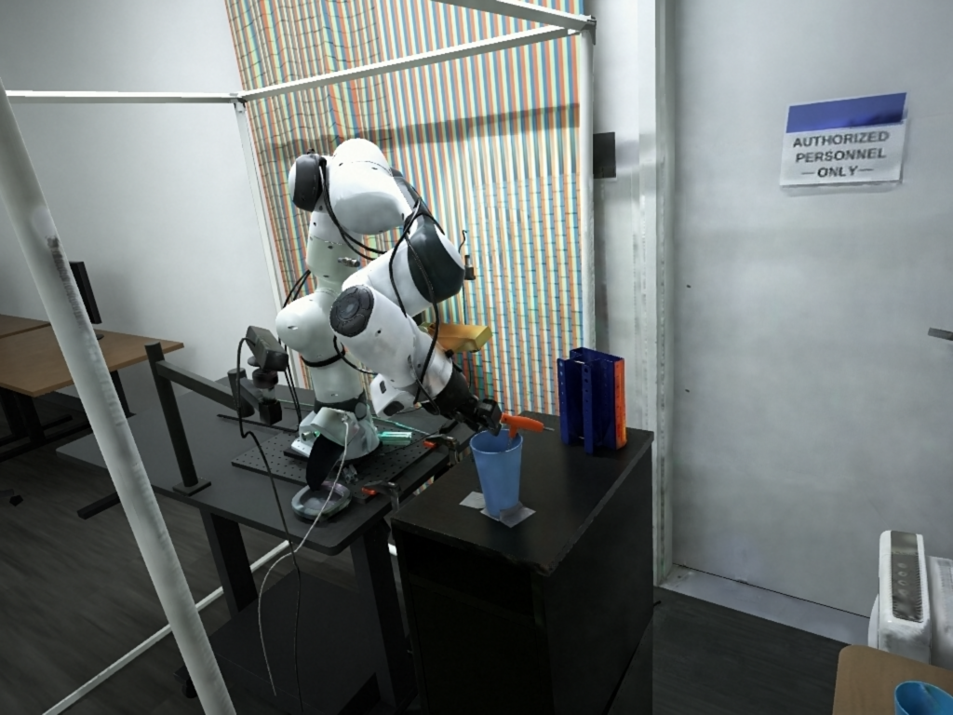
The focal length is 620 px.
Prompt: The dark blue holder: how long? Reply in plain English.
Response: 21.4 centimeters, roughly.

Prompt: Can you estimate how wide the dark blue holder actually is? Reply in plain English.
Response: Around 13.6 centimeters across.

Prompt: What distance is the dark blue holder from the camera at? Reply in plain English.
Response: Around 129.1 centimeters.

